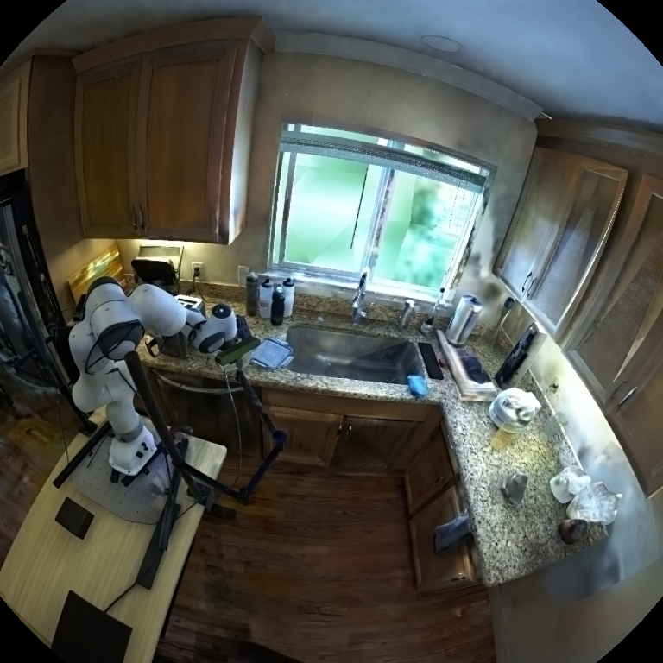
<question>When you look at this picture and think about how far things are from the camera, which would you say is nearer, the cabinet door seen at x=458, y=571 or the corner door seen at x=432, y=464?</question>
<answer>The cabinet door</answer>
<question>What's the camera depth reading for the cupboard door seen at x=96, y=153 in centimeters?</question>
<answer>About 88.1 cm</answer>
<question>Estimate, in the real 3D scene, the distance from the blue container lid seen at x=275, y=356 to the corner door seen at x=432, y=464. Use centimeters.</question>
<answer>About 104.8 cm</answer>
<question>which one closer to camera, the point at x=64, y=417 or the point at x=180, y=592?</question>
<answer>The point at x=180, y=592</answer>
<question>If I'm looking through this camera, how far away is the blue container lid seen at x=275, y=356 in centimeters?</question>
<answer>About 139.9 cm</answer>
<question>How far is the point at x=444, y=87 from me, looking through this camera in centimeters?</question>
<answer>About 100.3 cm</answer>
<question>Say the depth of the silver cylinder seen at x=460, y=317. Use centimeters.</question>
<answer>About 160.2 cm</answer>
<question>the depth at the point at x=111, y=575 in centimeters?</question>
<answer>About 51.6 cm</answer>
